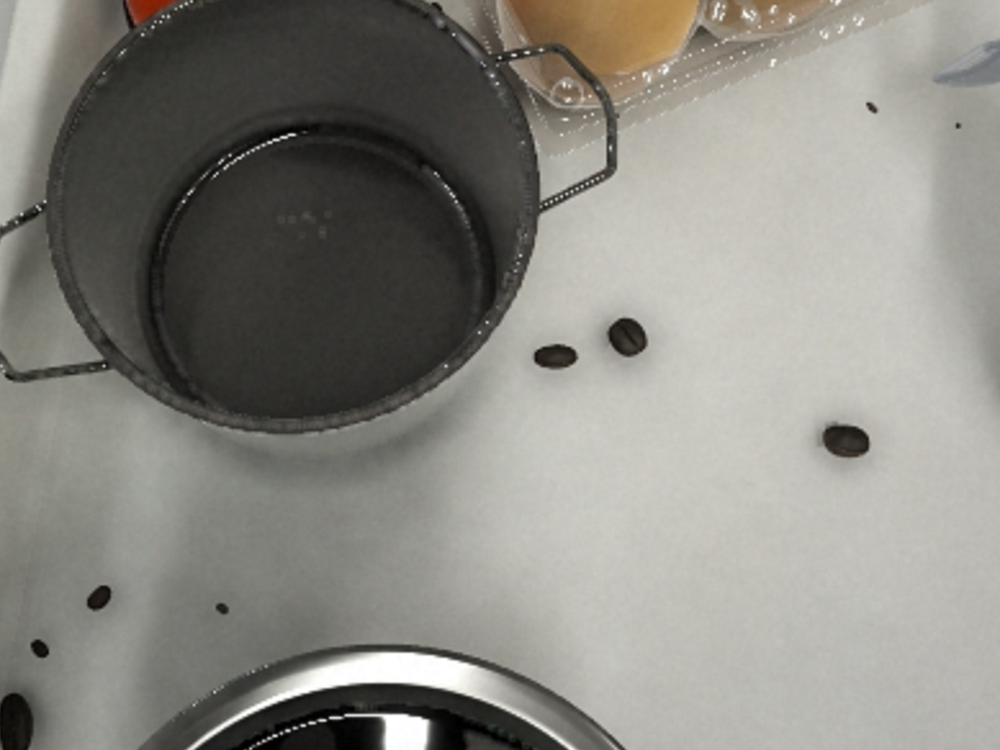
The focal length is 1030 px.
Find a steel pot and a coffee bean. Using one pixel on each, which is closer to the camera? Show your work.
Steel pot: pixel (271, 286), depth ≈ 26.0 cm
Coffee bean: pixel (14, 720), depth ≈ 23.1 cm
Comparison: 23.1 < 26.0
Answer: coffee bean
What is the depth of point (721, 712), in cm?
23.1
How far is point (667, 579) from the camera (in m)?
0.239
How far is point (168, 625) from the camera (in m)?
0.240
